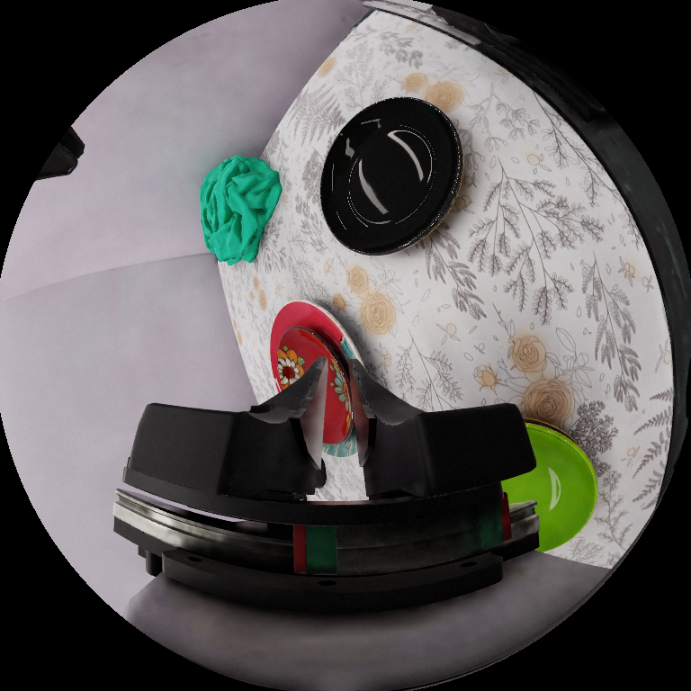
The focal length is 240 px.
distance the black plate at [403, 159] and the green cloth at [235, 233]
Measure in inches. 11.8in.
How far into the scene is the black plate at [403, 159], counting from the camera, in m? 0.153m.
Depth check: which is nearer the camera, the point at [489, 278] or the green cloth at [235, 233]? The point at [489, 278].
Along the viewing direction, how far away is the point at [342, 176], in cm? 20.3cm.
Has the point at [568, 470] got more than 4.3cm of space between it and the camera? Yes.
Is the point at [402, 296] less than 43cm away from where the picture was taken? Yes.
